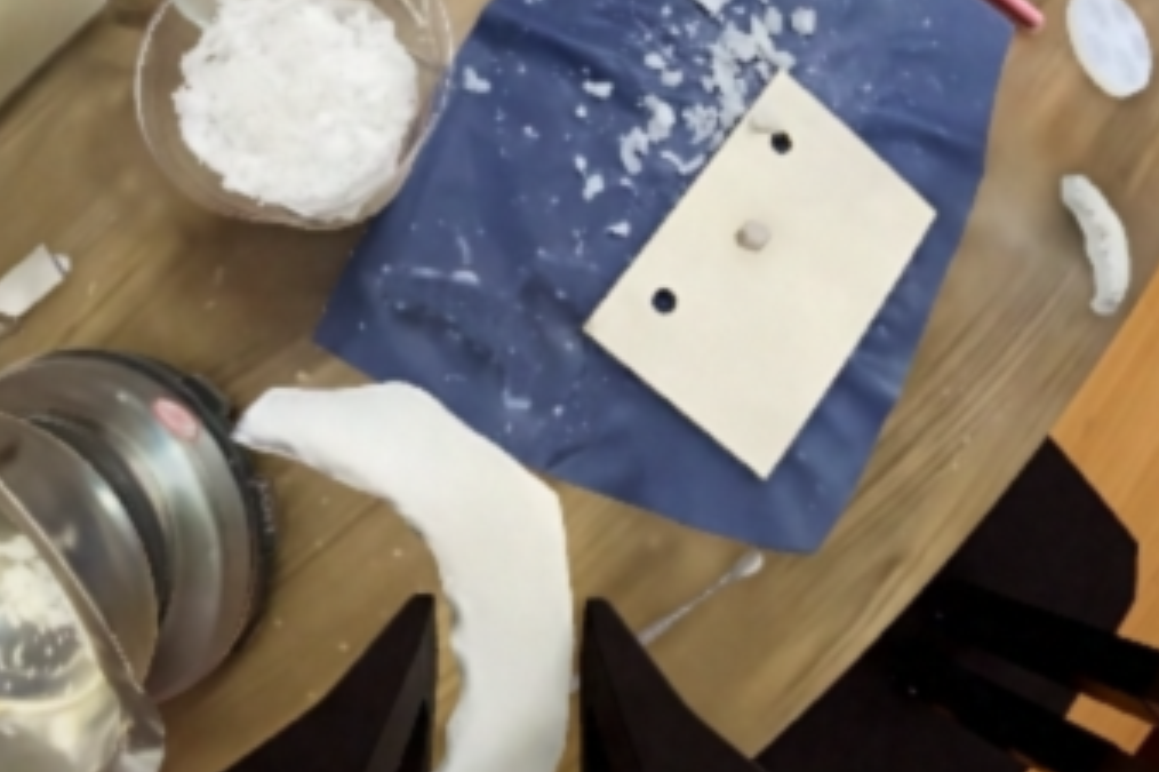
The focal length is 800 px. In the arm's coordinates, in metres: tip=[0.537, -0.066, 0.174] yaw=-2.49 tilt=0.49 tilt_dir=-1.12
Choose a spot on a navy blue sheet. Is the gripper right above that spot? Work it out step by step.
Navy blue sheet: at (464, 324)
Spot straight below the gripper: (461, 471)
Gap right in the picture ≈ -0.001 m
Gap up in the picture ≈ 0.058 m
Picture right, in the arm's axes = (cos(yaw), sin(yaw)) = (cos(-2.49), sin(-2.49)) = (-0.795, -0.606)
Picture up, in the arm's axes = (-sin(yaw), cos(yaw)) = (0.606, -0.795)
Move = gap right × picture right + gap up × picture up = -0.001 × (-0.795, -0.606) + 0.058 × (0.606, -0.795) = (0.036, -0.046) m
Goal = tip + move = (0.537, -0.066) + (0.036, -0.046) = (0.573, -0.112) m
Distance to move = √(0.036² + (-0.046)²) = 0.058 m
Lined up (within 0.02 m)? 0.058 ≥ 0.02, so no
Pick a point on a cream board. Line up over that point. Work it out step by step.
Cream board: at (769, 355)
Spot straight below the gripper: (461, 471)
Gap right in the picture ≈ 0.126 m
Gap up in the picture ≈ 0.050 m
Picture right, in the arm's axes = (cos(yaw), sin(yaw)) = (cos(-2.49), sin(-2.49)) = (-0.795, -0.606)
Picture up, in the arm's axes = (-sin(yaw), cos(yaw)) = (0.606, -0.795)
Move = gap right × picture right + gap up × picture up = 0.126 × (-0.795, -0.606) + 0.050 × (0.606, -0.795) = (-0.070, -0.116) m
Goal = tip + move = (0.537, -0.066) + (-0.070, -0.116) = (0.467, -0.182) m
Distance to move = √((-0.070)² + (-0.116)²) = 0.135 m
Lined up to begin with (within 0.02 m)? 0.135 ≥ 0.02, so no
